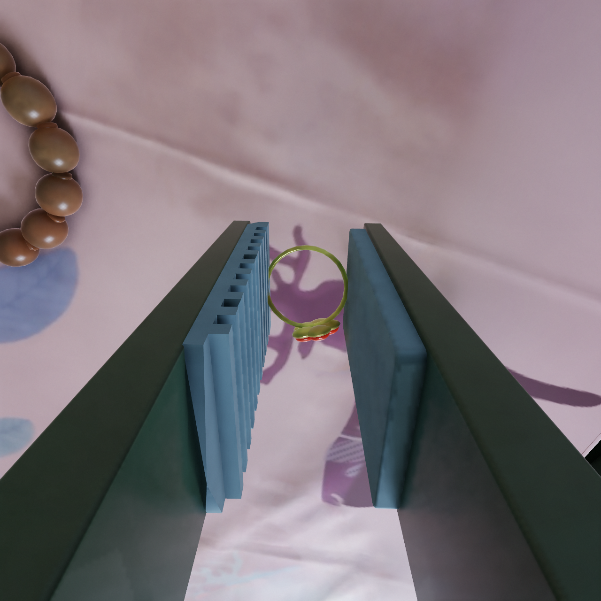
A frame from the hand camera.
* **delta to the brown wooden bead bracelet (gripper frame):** Left 3.8 inches / up 1.4 inches / forward 2.9 inches.
